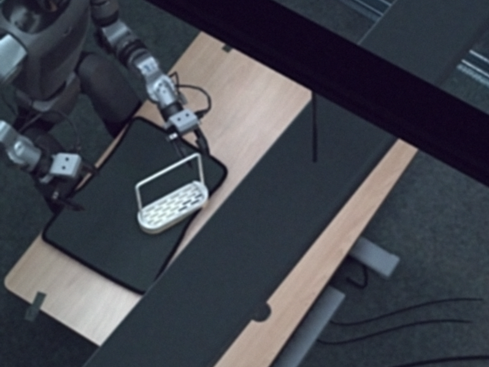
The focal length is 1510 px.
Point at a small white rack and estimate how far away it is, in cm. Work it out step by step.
Location: (165, 207)
Edges: (138, 213), (203, 179)
Size in pixels = √((203 − 138)² + (213 − 179)²) = 73 px
True size ≈ 16.2 cm
Distance = focal length × true size / size in pixels = 1510 × 16.2 / 73 = 335.1 cm
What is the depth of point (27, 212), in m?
4.065
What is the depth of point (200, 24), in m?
1.565
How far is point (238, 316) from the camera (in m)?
1.655
